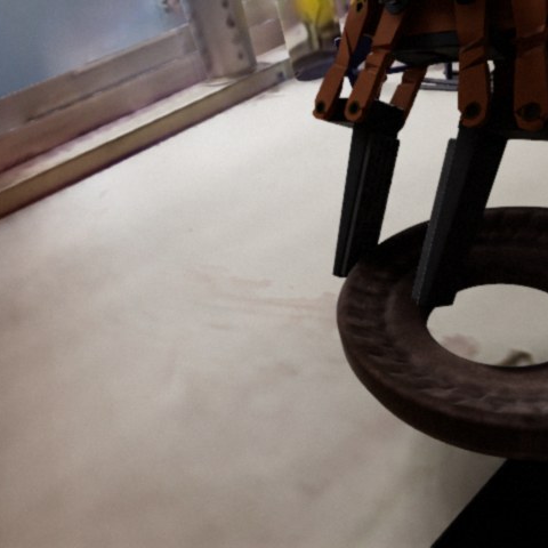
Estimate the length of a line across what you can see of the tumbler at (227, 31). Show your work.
Physical size ≈ 9.4 cm
Endpoints: (195, 43), (247, 25)
Apparent size = √((247 - 195)² + (43 - 25)²) = 55 px
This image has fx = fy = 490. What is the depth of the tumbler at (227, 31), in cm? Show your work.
Distance = focal length × physical size / apparent size = 490 × 9.4 / 55 = 83.7 cm
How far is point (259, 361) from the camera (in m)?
0.29
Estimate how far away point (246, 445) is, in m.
0.24
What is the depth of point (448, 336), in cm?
26.1
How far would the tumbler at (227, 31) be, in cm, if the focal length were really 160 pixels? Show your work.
Distance = focal length × physical size / apparent size = 160 × 9.4 / 55 = 27.3 cm
